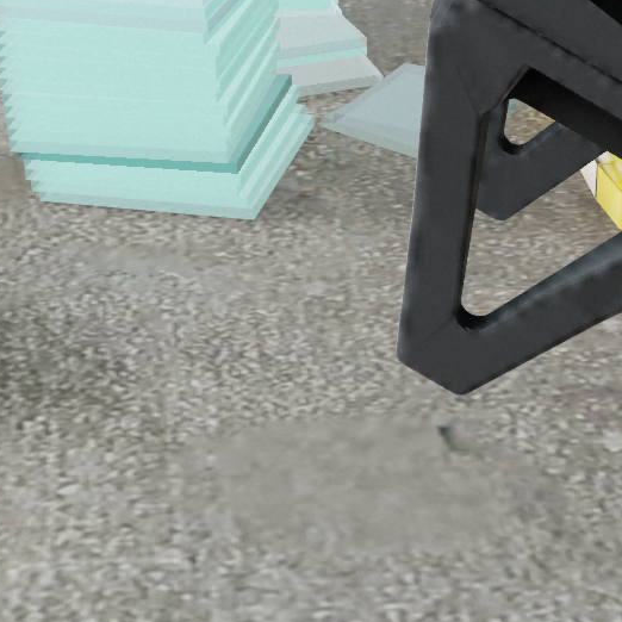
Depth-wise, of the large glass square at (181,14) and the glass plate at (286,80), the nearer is the large glass square.
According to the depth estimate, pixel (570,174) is thirty-nine centimetres from the camera.
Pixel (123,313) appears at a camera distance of seventy centimetres.
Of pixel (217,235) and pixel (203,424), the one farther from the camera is pixel (217,235).
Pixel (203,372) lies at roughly sixty-six centimetres from the camera.
